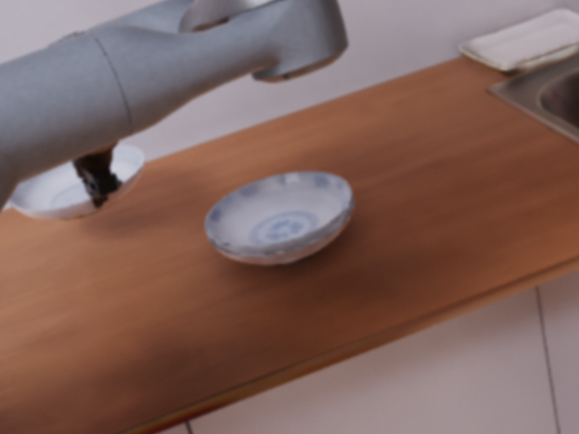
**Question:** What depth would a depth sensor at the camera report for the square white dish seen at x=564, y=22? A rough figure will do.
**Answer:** About 182 centimeters.

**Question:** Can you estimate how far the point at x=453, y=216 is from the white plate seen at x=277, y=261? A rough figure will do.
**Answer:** About 24 centimeters.

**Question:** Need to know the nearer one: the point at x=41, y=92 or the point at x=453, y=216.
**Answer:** The point at x=41, y=92.

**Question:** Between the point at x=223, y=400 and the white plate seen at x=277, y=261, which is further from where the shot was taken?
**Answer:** The white plate seen at x=277, y=261.

